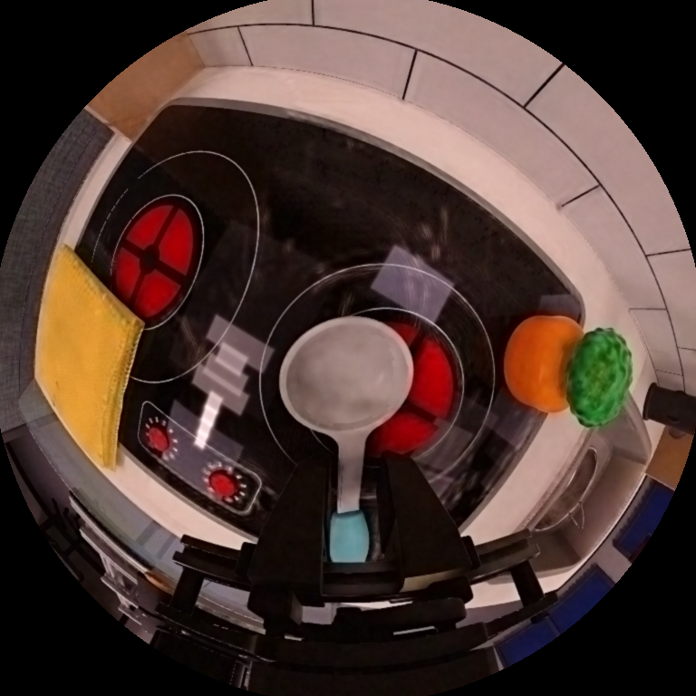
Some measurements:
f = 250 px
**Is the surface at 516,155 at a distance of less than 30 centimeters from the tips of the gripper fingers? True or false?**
true

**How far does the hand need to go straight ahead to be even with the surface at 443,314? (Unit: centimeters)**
1.7 centimeters

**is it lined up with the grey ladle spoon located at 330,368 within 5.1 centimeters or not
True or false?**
true

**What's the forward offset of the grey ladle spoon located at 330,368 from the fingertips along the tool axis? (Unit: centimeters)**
0.6 centimeters

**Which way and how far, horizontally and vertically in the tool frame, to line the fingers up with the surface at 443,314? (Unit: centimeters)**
right by 3.1 centimeters; up by 5.4 centimeters

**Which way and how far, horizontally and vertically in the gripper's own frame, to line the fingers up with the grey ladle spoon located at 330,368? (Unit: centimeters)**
left by 0.9 centimeters; up by 3.9 centimeters

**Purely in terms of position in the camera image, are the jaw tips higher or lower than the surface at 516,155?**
lower

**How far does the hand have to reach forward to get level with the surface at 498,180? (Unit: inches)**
1.5 inches

